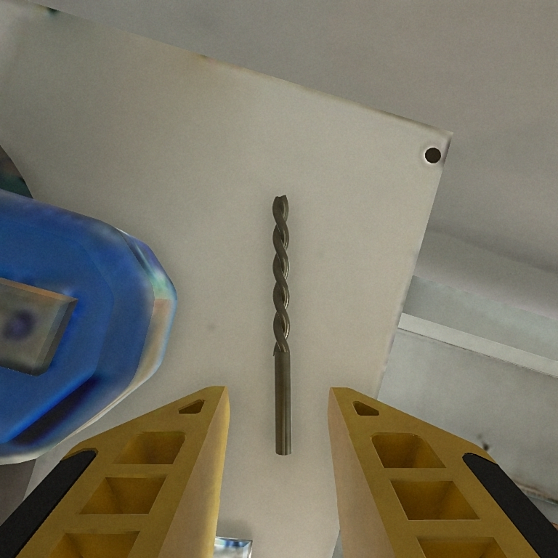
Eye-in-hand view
Q: Report the depth value at point [62, 434].
A: about 87 mm
Q: Report the depth value at point [461, 320].
A: about 150 mm
Q: Report the depth value at point [18, 204].
A: about 88 mm
Q: Report the depth value at point [390, 450].
A: about 76 mm
Q: Report the depth value at point [491, 439].
A: about 303 mm
